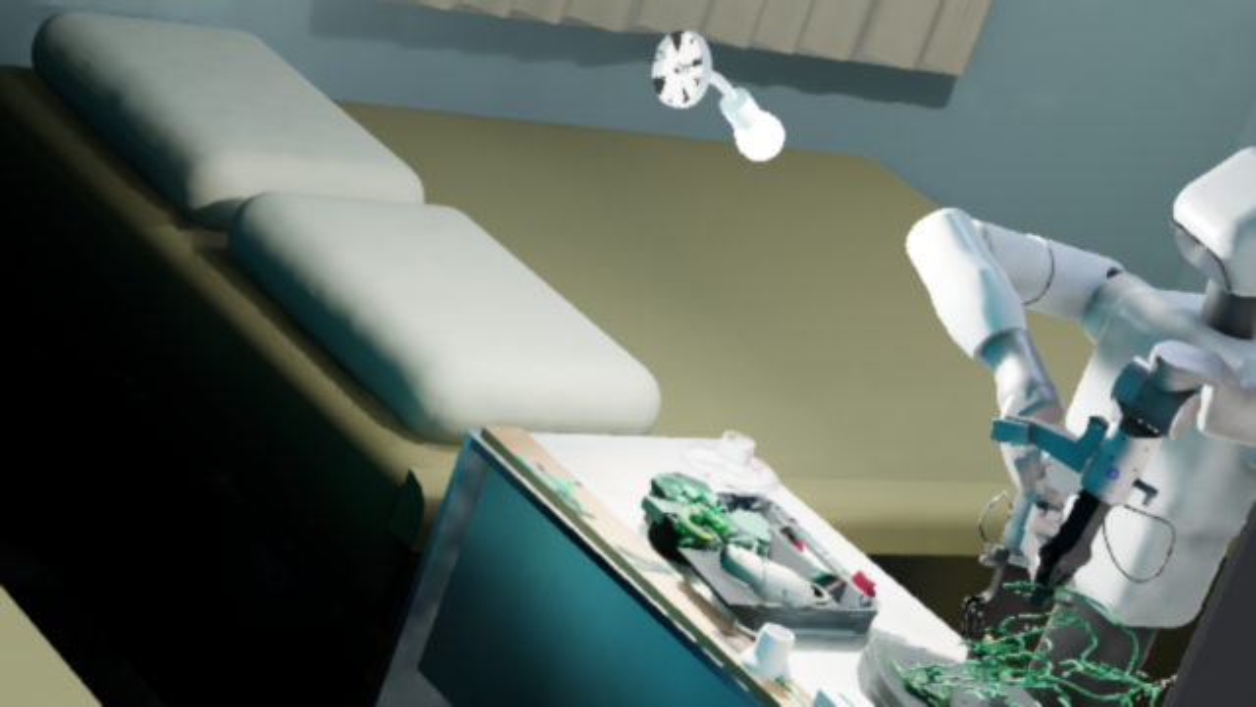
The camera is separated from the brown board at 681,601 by 434 cm.
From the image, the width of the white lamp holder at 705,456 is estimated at 12 cm.
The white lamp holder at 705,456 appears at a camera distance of 480 cm.
